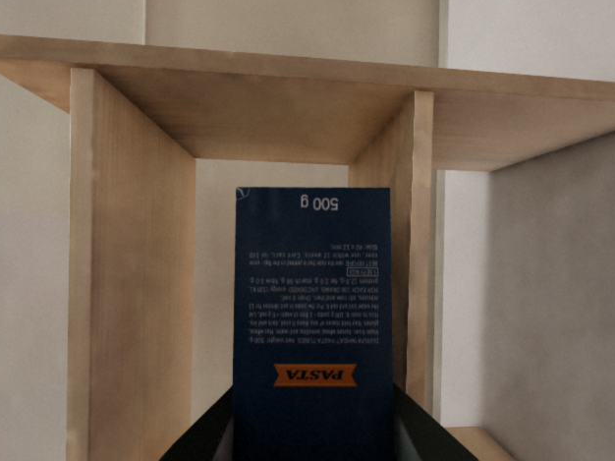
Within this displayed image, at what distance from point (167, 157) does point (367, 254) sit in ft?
0.795

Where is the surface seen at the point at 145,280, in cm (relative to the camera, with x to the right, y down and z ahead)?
(-14.1, 4.4, 23.9)

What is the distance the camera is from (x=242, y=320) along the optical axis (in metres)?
0.126

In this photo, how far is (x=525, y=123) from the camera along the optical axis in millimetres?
242

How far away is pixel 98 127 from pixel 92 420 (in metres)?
0.187

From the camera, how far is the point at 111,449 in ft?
0.629

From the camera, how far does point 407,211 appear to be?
197 mm

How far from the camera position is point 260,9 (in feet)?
1.747

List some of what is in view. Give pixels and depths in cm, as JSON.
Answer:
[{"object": "blue pasta box", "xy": [318, 390], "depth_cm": 12.3}, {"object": "light wooden shelf", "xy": [209, 112], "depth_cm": 23.5}]

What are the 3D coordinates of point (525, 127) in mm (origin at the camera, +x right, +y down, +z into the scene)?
(191, -90, 250)

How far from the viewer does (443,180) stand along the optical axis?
52.3 centimetres

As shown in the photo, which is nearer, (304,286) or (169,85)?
(304,286)

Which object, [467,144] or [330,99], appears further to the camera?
[467,144]

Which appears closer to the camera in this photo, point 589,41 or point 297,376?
point 297,376

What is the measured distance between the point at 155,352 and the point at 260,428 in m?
0.187

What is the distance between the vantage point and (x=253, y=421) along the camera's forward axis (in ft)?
0.398

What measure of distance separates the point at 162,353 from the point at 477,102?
35.4cm

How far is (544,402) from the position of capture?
303 mm
